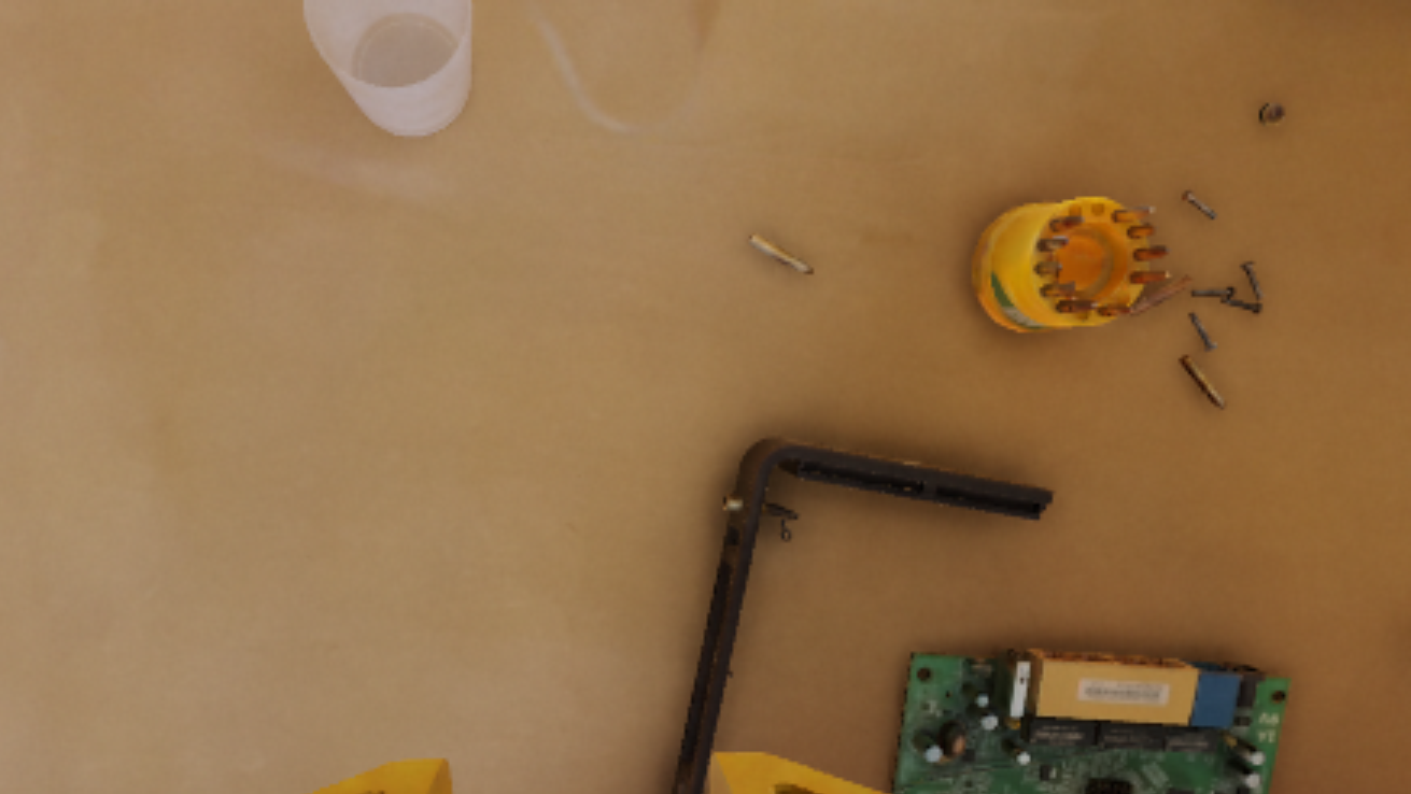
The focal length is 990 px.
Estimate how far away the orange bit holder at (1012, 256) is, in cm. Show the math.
Actual size ≈ 3.9 cm
Edge pixels: (1053, 204), (1067, 325)
Apparent size = √((1067 - 1053)² + (325 - 204)²) = 122 px
Distance = focal length · actual size / apparent size = 990 · 3.9 / 122 = 31.6 cm
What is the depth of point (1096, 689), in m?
0.355
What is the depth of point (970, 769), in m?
0.370
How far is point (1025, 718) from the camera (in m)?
0.367
